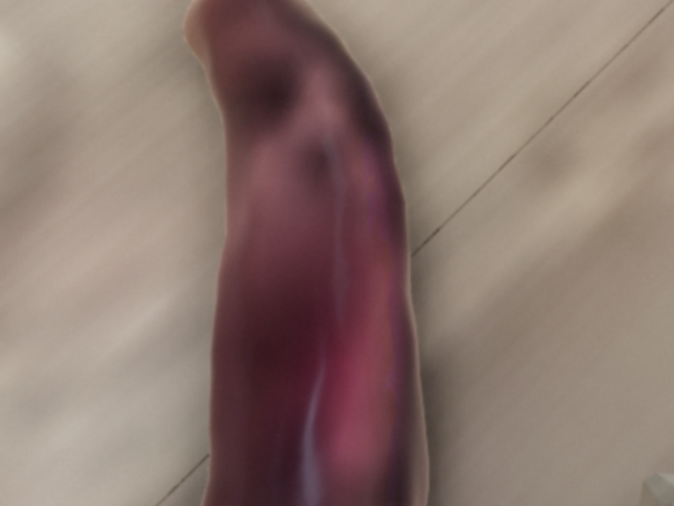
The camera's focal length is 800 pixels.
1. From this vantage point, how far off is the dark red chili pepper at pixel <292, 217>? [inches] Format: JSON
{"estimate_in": 5.3}
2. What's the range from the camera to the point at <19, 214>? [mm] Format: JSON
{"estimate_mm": 172}
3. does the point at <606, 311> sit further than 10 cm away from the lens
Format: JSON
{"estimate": true}
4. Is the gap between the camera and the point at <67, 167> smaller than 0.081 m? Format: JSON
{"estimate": false}
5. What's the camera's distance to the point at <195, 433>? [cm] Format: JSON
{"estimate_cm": 15.8}
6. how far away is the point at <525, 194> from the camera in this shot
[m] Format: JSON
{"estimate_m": 0.171}
